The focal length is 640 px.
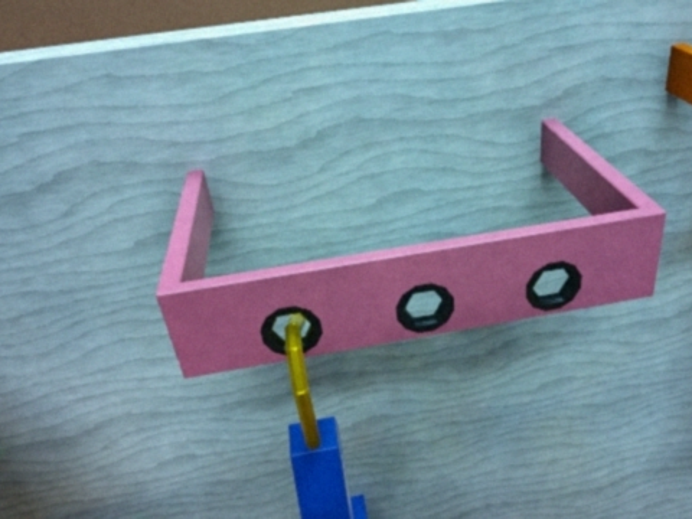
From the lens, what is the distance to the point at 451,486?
23.6cm

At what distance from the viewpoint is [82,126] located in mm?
155

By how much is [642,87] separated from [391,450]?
14.1 centimetres

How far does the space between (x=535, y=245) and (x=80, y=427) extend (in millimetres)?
152

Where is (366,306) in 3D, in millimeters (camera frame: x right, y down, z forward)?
(4, 9, 122)

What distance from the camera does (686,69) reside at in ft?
0.51

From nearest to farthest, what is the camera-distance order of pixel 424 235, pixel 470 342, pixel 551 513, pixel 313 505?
pixel 313 505, pixel 424 235, pixel 470 342, pixel 551 513

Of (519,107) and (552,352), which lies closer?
(519,107)

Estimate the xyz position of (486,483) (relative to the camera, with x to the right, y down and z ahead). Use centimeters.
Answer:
(5.3, 8.4, 23.8)

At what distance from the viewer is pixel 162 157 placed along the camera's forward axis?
0.16m

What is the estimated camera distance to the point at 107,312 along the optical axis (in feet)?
0.60

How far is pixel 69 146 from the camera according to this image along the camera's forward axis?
157mm

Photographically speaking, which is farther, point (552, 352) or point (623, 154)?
point (552, 352)

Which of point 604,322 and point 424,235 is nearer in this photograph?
point 424,235

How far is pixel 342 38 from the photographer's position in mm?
150

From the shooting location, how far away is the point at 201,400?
0.20 meters

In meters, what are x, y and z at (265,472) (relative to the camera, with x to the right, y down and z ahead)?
(-0.027, 0.072, 0.221)

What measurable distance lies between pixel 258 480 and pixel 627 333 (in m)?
0.13

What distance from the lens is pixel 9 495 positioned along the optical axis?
21.3cm

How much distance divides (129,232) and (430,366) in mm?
99

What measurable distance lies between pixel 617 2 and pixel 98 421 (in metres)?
0.19

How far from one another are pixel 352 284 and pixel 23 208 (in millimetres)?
93

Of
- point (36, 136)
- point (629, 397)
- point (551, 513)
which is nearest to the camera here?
point (36, 136)
